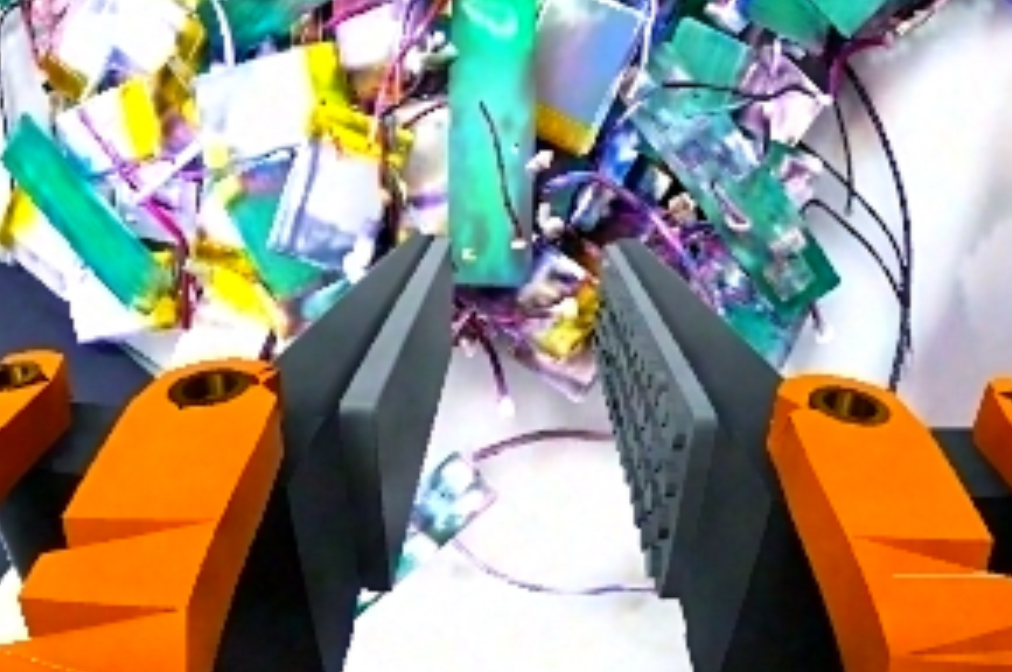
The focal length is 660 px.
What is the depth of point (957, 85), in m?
0.139
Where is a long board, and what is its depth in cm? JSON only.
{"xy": [54, 183], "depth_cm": 13.7}
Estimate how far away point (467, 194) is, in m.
0.129
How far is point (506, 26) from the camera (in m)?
0.120
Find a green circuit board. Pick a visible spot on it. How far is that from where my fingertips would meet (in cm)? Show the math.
Where the fingertips would meet: at (523, 299), depth ~ 11.1 cm
Green circuit board: at (491, 75), depth ~ 12.3 cm
Ahead = object depth - fingertip depth = 12.3 - 11.1 = 1.2 cm
Right of the fingertips ~ -0.6 cm
Down from the fingertips ~ -4.7 cm
Total distance = sqrt(ahead**2 + right**2 + down**2) = sqrt(1.2**2 + (-0.6)**2 + (-4.7)**2) = 4.9 cm
